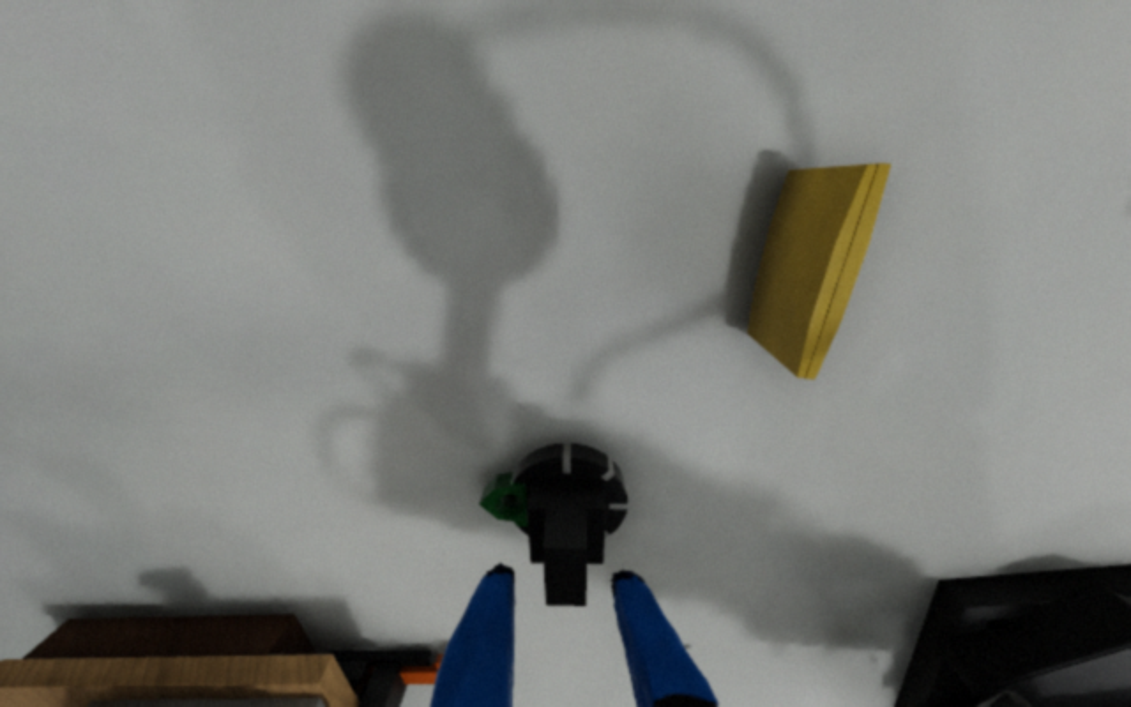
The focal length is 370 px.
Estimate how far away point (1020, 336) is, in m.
0.109
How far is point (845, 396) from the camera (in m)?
0.119
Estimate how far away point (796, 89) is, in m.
0.086
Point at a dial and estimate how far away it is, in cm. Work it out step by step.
Position in the image: (575, 511)
Edge pixels: (528, 454), (601, 563)
Apparent size = sqrt((601 - 528)^2 + (563 - 454)^2) = 131 px
Actual size ≈ 4.2 cm
Depth = focal length * actual size / apparent size = 370 * 4.2 / 131 = 11.9 cm
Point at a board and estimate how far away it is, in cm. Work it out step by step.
Position in the image: (251, 651)
Edge pixels: (180, 617), (180, 699)
Apparent size = 699 - 617 = 82 px
Actual size ≈ 3.7 cm
Depth = focal length * actual size / apparent size = 370 * 3.7 / 82 = 16.7 cm
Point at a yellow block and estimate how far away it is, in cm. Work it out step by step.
Position in the image: (827, 237)
Edge pixels: (777, 360), (842, 166)
Apparent size = sqrt((842 - 777)^2 + (360 - 166)^2) = 205 px
Actual size ≈ 4.3 cm
Depth = focal length * actual size / apparent size = 370 * 4.3 / 205 = 7.8 cm
